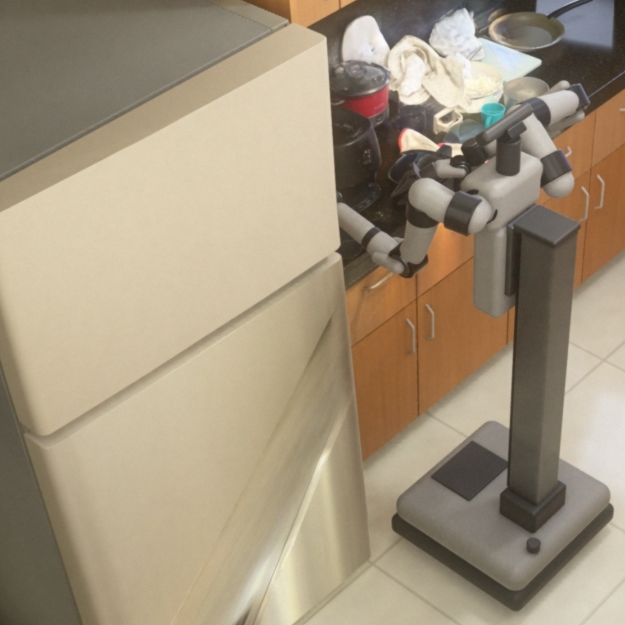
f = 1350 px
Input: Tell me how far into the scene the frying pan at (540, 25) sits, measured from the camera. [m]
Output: 4.68 m
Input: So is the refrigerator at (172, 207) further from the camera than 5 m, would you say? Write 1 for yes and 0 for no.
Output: 0
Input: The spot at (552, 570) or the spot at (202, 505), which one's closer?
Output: The spot at (202, 505)
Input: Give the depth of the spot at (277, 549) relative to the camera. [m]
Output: 3.66 m
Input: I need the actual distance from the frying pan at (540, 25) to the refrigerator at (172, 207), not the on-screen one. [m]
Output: 2.27 m
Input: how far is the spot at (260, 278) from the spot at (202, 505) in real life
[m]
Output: 0.61 m
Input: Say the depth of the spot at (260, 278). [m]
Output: 3.15 m
